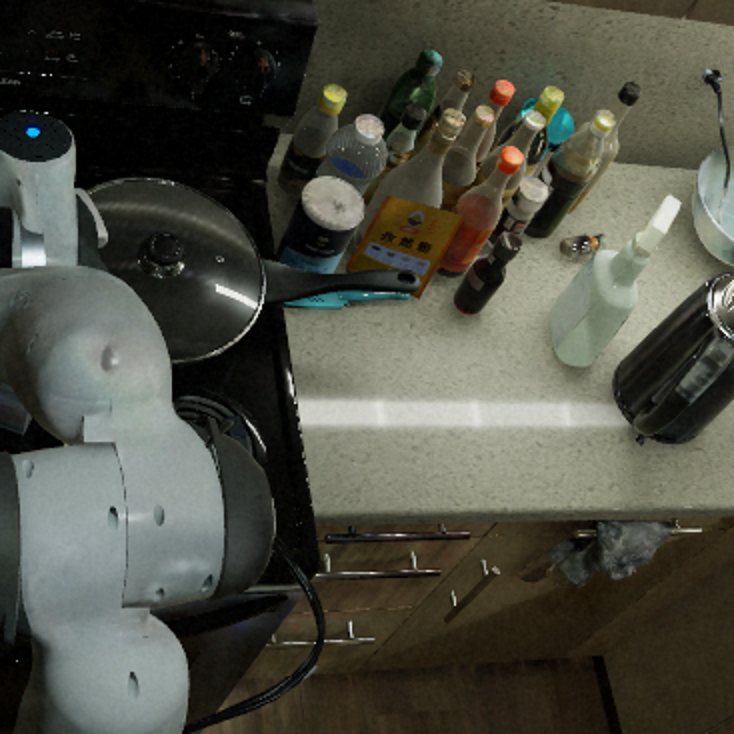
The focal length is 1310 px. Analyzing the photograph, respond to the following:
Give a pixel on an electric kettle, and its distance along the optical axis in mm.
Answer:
(653, 387), 1778 mm

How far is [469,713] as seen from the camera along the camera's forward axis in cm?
247.2

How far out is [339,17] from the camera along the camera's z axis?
1.722m

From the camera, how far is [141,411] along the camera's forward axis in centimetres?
86.5

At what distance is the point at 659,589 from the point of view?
221.3 centimetres

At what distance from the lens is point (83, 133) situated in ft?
5.439

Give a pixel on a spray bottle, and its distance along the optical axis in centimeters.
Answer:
(615, 301), 174.0 centimeters

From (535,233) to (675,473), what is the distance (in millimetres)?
412

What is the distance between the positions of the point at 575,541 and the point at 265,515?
109.4 cm

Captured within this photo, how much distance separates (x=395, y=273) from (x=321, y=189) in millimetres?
160

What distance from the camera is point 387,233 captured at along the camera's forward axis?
68.90 inches

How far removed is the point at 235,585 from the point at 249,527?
0.139 ft

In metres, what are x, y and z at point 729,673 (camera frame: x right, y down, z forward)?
(0.590, 0.497, 2.144)

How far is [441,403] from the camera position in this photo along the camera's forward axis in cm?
175.9

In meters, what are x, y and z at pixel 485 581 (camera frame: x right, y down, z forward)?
(0.174, 0.312, 1.931)

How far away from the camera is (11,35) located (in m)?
1.495
